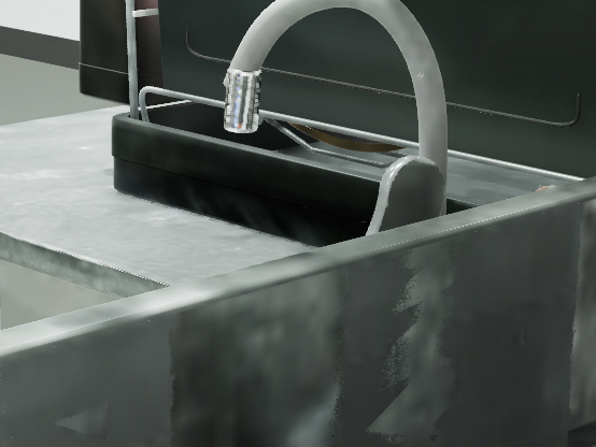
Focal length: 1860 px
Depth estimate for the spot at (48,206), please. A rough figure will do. The spot at (48,206) sits about 104 cm away.
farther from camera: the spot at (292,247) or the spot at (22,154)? The spot at (22,154), it's more distant.
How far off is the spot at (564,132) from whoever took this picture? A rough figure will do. I'd estimate 86 cm.
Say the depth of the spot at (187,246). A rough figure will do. The depth is 97 cm.
